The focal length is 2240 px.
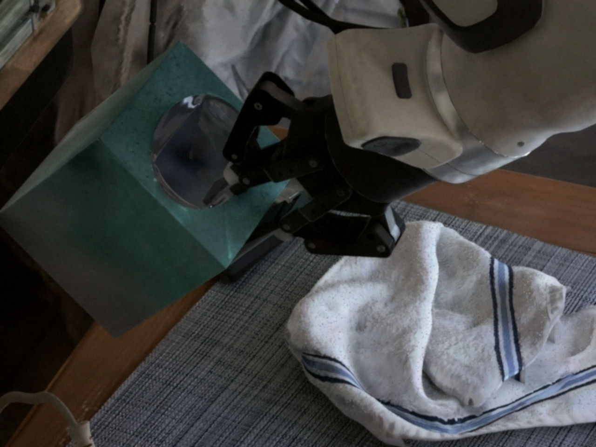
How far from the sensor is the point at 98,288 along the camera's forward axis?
142.2 cm

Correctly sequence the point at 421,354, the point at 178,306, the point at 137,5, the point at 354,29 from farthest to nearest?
the point at 137,5 > the point at 178,306 > the point at 421,354 > the point at 354,29

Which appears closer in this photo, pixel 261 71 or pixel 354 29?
pixel 354 29

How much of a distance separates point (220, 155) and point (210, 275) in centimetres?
11.8

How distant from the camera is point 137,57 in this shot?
6.649 feet

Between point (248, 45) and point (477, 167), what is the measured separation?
792 millimetres

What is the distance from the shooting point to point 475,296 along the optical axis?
1590mm

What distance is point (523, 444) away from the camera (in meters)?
1.498

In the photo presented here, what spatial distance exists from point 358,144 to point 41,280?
3.350 feet

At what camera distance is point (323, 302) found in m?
1.568

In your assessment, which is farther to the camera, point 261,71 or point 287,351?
point 261,71

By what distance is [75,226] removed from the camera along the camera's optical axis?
4.575 ft

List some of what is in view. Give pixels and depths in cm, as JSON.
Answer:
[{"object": "teal box", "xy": [88, 210], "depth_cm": 137.9}, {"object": "white towel", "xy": [398, 334], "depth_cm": 154.1}]

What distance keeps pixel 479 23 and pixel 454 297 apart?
445 mm

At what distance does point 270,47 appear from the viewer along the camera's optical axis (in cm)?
202.6

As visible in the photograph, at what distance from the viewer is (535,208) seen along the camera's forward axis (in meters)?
1.710

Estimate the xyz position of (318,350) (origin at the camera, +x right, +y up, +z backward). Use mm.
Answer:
(14, -87, -1529)

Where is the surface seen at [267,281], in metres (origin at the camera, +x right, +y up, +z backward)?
(-0.022, -0.043, -1.646)
